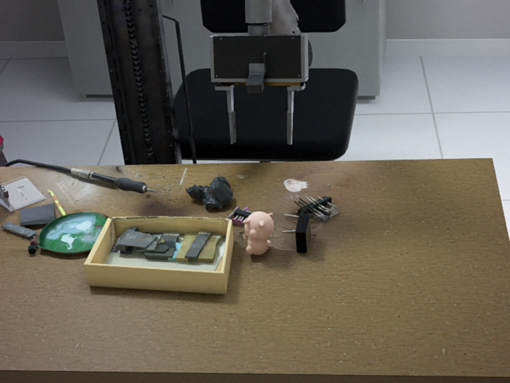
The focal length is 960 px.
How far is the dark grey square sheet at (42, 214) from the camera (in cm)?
163.5
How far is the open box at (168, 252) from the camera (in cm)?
160.7
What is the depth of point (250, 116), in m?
2.654
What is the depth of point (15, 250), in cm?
165.8
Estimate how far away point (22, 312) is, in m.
1.507
